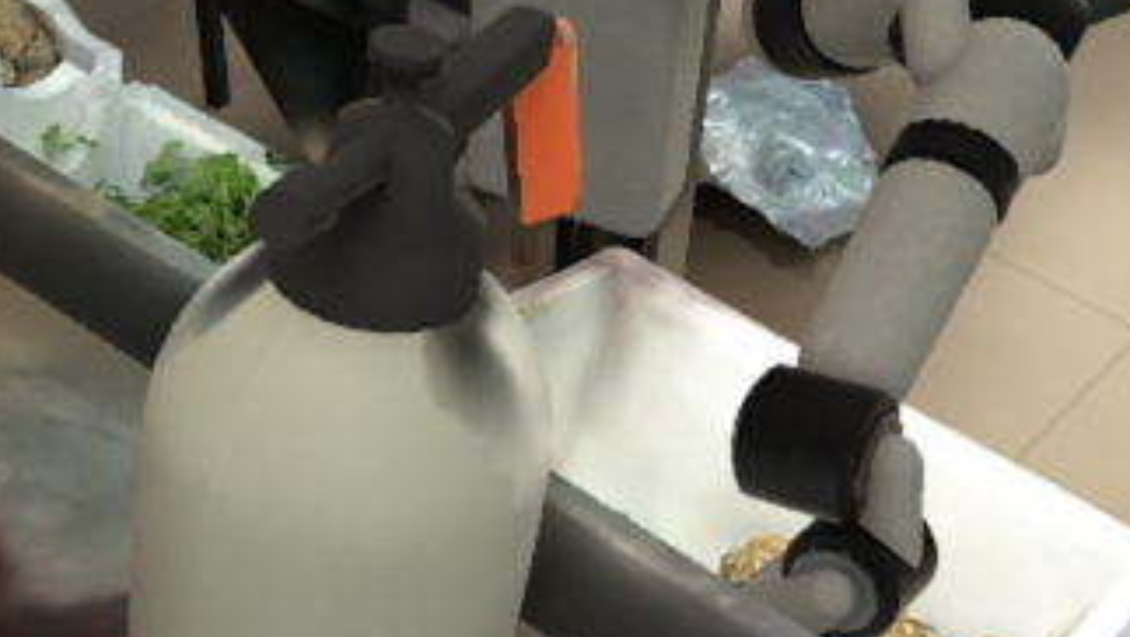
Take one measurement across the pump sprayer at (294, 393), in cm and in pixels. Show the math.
Actual span ≈ 12.2 cm
Edges: (151, 378), (552, 422)
Span in the image = √((552 - 151)² + (422 - 378)²) = 403 px
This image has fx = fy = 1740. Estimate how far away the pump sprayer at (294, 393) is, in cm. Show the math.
Depth = focal length × actual span / span in the image = 1740 × 12.2 / 403 = 52.7 cm
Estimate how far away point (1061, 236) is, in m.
2.535
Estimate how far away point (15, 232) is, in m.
0.792
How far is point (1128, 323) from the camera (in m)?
2.403
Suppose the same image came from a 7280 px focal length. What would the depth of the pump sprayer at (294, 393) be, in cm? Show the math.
Depth = focal length × actual span / span in the image = 7280 × 12.2 / 403 = 220.4 cm
